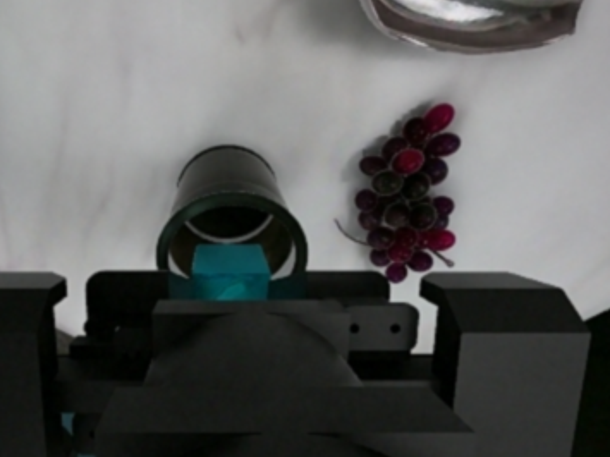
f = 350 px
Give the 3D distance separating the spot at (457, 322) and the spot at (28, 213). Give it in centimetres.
31cm.

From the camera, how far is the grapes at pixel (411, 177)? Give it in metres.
0.28m.

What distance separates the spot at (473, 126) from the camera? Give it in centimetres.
31cm.

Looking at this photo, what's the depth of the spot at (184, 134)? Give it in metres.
0.25m.

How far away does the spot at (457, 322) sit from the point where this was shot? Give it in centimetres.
10cm.

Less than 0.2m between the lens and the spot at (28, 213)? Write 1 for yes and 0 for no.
0

